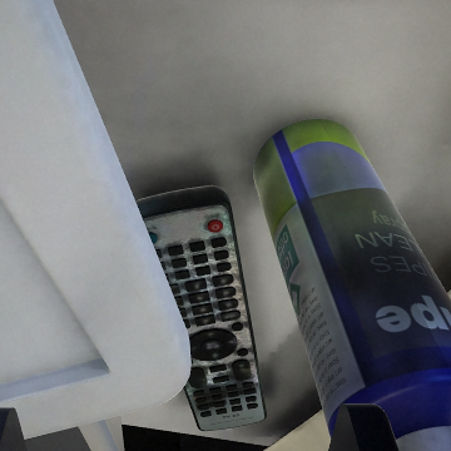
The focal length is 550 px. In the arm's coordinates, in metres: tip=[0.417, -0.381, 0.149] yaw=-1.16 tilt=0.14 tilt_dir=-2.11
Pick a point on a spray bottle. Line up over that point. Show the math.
Spray bottle: at (377, 311)
Spot straight below the gripper: (148, 52)
Error right in the picture: about 0.063 m
Error up in the picture: about -0.034 m
Picture right, in the arm's axes = (cos(yaw), sin(yaw)) = (cos(-1.16), sin(-1.16)) = (0.399, -0.917)
Picture up, in the arm's axes = (-sin(yaw), cos(yaw)) = (0.917, 0.399)
Move = error right * picture right + error up * picture up = 0.063 * (0.399, -0.917) + (-0.034) * (0.917, 0.399) = (-0.006, -0.071) m
New position = tip + move = (0.417, -0.381) + (-0.006, -0.071) = (0.411, -0.452) m
Distance to move = sqrt((-0.006)^2 + (-0.071)^2) = 0.071 m
Lined up to begin with (within 0.02 m)? 0.071 >= 0.02, so no
